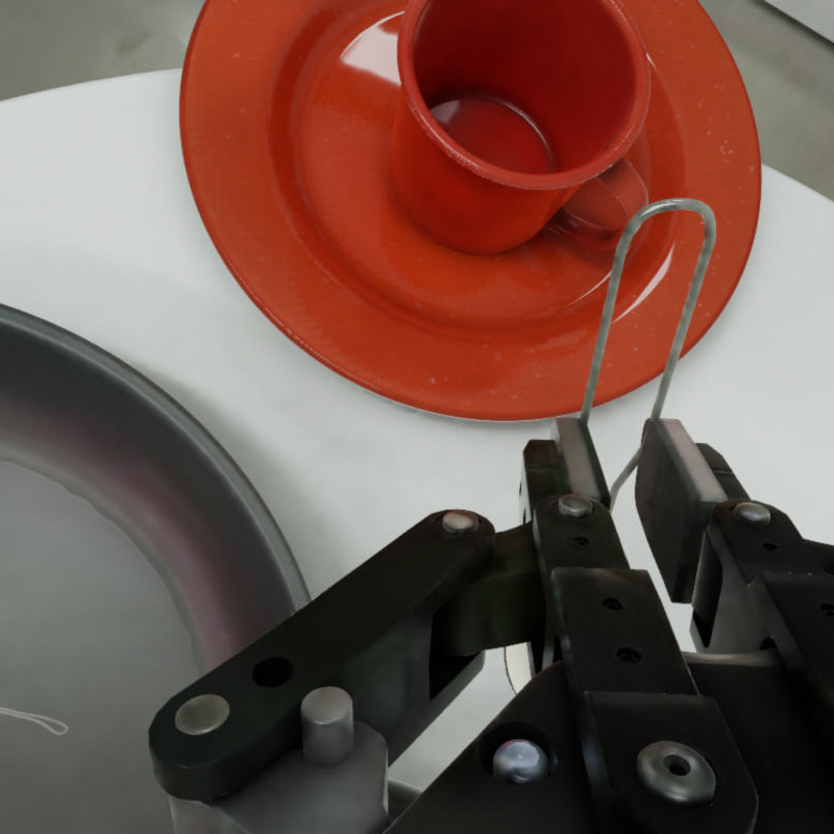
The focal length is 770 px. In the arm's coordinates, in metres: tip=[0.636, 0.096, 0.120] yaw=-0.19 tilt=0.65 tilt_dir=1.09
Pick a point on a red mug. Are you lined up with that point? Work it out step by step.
Red mug: pixel (462, 145)
Going straight down, the gripper lands at: (452, 512)
Error right in the picture ≈ -0.005 m
Error up in the picture ≈ 0.163 m
Picture right, in the arm's axes = (cos(yaw), sin(yaw)) = (cos(-0.19), sin(-0.19)) = (0.982, -0.189)
Picture up, in the arm's axes = (-sin(yaw), cos(yaw)) = (0.189, 0.982)
Move = error right × picture right + error up × picture up = -0.005 × (0.982, -0.189) + 0.163 × (0.189, 0.982) = (0.026, 0.161) m
Target = tip + move = (0.636, 0.096) + (0.026, 0.161) = (0.662, 0.257) m
Distance to move = √(0.026² + 0.161²) = 0.163 m
Lined up (within 0.02 m)? 0.163 ≥ 0.02, so no
